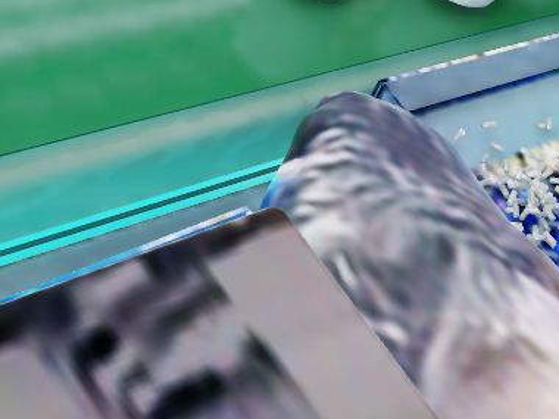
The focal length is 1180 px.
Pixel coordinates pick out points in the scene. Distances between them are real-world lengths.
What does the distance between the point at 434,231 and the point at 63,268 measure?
155 millimetres

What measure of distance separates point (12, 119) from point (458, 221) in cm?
20.7

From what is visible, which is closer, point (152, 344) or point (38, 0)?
point (152, 344)

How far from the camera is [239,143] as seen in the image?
57.3cm

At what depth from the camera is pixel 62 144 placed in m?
0.538

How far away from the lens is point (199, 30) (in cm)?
61.6

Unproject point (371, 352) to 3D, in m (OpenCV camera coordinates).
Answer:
(0.027, 0.042, 0.344)

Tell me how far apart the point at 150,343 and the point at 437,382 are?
0.137 meters

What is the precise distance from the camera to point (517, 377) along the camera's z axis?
43.4cm

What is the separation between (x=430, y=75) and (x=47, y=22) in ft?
0.630

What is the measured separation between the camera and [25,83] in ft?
1.825

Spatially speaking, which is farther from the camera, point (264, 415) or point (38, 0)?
point (38, 0)

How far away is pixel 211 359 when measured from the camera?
0.326 meters

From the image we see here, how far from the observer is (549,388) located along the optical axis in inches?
17.17

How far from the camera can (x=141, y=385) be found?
1.031ft

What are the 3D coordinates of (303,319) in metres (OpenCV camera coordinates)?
(0.007, 0.032, 0.344)

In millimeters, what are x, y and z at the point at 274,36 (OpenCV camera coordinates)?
(-3, -93, 632)

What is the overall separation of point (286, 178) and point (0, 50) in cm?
16.5

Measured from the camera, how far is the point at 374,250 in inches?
17.85

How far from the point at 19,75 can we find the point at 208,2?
4.75 inches
